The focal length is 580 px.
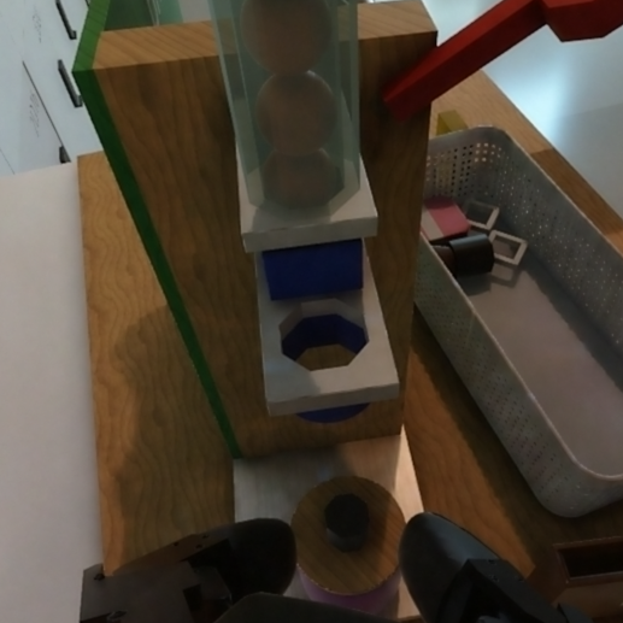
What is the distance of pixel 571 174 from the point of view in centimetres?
45.3

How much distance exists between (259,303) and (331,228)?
0.092ft

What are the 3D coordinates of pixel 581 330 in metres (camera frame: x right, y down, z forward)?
(0.167, 0.012, 0.354)

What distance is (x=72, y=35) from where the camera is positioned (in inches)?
69.59

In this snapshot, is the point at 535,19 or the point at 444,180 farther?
the point at 444,180

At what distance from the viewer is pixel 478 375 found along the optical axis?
1.025 ft

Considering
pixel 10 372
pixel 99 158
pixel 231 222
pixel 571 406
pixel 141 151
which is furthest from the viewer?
pixel 99 158

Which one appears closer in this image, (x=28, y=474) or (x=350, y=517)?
(x=350, y=517)

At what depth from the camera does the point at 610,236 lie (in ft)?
1.334

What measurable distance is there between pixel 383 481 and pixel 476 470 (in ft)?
0.167

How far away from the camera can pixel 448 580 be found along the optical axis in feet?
0.451

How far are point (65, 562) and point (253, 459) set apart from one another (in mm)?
107

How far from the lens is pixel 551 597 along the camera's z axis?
0.222 meters

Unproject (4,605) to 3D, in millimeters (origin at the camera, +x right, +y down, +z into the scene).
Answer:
(-151, 145, 289)

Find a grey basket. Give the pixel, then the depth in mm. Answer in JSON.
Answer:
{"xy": [576, 434], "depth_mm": 310}

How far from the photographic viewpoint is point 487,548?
0.146 metres

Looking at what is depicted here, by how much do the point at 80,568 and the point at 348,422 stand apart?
15.5cm

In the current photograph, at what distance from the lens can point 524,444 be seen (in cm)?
28.4
